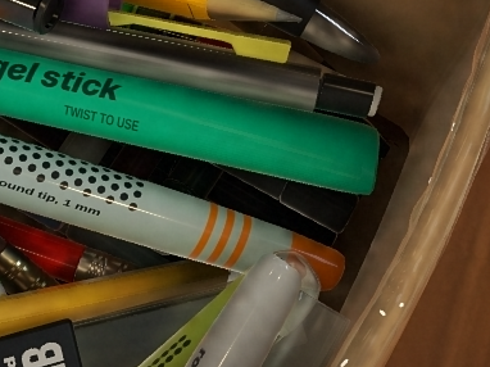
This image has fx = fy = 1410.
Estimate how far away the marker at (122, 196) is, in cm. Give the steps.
Physical size: about 1.2 cm
Edge pixels: (111, 235), (129, 176)
Apparent size = sqrt((129 - 111)^2 + (235 - 176)^2) = 62 px
Distance = focal length * physical size / apparent size = 1410 * 1.2 / 62 = 27.3 cm
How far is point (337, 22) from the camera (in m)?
0.27
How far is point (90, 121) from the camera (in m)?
0.26
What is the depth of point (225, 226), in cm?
26.8
